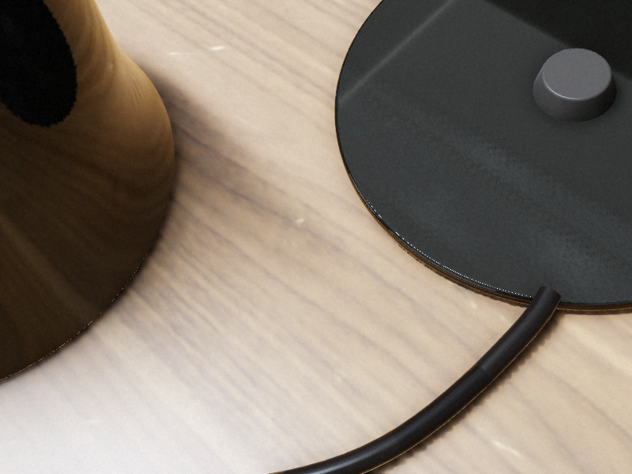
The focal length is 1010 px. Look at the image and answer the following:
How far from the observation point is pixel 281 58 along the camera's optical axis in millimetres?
404

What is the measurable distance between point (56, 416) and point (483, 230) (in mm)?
157

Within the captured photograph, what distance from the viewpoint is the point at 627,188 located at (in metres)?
0.343

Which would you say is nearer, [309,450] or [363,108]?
[309,450]

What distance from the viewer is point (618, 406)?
311 mm

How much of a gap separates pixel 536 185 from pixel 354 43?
0.096 meters

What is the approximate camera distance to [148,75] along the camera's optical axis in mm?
410

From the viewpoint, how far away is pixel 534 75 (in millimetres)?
374

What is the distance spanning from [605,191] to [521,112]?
0.044m

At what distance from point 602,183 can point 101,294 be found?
176 millimetres

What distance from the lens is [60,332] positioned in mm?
343

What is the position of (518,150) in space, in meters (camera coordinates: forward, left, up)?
(0.358, -0.071, 0.031)

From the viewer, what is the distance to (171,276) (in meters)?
0.358

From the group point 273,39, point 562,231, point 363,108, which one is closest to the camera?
point 562,231

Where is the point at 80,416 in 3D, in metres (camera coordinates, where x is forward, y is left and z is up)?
(0.334, 0.079, -0.060)

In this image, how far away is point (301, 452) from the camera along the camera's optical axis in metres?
0.317

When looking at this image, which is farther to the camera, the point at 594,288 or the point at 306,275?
the point at 306,275
